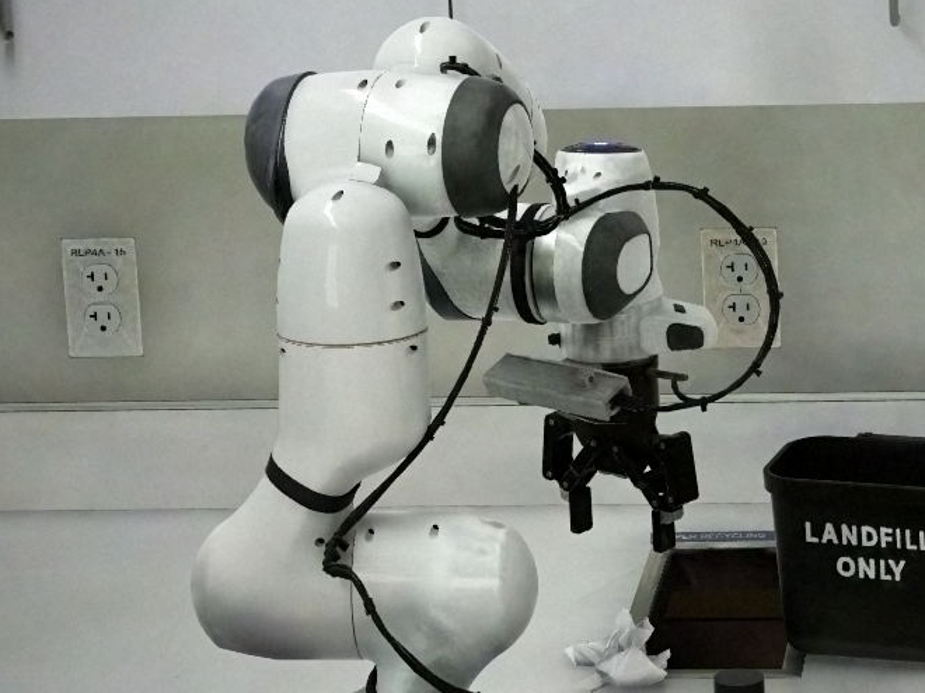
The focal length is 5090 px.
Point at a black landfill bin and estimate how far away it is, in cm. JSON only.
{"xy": [910, 517], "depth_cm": 427.4}
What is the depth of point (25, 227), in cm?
478.0
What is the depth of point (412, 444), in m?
3.717
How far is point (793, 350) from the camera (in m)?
4.746
